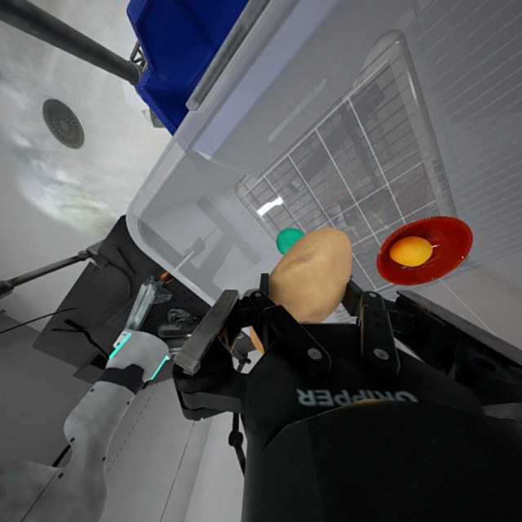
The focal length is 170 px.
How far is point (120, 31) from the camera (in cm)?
75.1
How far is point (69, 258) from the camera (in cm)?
41.4
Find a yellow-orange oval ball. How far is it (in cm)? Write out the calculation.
Position in the image: (418, 251)
Endpoints: (411, 236), (411, 266)
Apparent span = 266 - 236 = 30 px
Real span: about 6.2 cm
Distance from the camera = focal length * real span / apparent span = 170 * 6.2 / 30 = 35.1 cm
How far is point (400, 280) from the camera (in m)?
0.383
